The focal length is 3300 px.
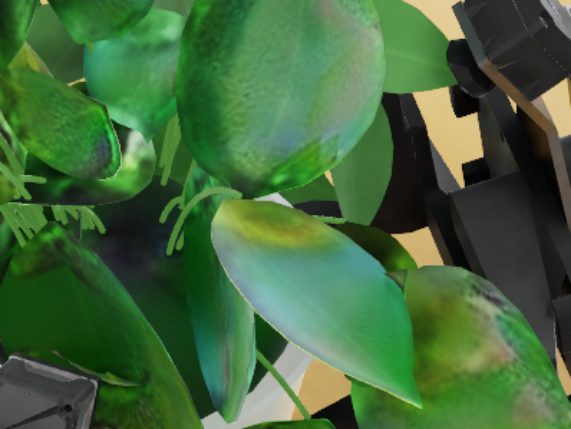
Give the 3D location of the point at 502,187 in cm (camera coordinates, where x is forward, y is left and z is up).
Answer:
(94.7, -6.2, 0.8)

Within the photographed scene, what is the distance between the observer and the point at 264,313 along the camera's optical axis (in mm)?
801

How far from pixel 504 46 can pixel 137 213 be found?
114 mm

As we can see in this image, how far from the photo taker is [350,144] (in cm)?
84.3

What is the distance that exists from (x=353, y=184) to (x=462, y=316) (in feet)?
0.315

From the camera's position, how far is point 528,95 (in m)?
0.906

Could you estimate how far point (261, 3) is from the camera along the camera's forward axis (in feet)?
2.850

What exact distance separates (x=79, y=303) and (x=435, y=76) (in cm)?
11.7

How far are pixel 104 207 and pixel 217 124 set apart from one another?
0.216ft

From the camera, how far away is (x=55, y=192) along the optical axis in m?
0.887

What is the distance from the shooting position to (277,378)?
2.897 feet

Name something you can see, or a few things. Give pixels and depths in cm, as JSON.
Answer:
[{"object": "green plant", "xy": [175, 223], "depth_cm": 92.0}]

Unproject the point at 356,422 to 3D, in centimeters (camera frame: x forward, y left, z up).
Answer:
(92.5, -2.0, -5.8)

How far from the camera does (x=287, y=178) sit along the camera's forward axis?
855 millimetres

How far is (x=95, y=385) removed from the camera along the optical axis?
86.6 centimetres
